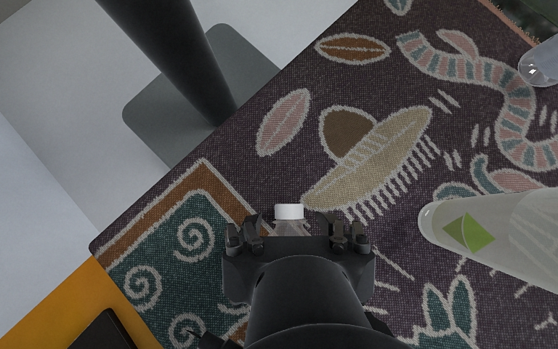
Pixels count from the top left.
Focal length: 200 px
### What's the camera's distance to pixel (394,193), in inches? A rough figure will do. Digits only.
10

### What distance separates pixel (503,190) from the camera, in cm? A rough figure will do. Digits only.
26

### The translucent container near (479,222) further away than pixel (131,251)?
No

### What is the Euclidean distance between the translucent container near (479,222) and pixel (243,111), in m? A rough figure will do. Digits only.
0.28

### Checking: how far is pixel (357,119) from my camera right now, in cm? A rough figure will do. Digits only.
27

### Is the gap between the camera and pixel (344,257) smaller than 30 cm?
Yes

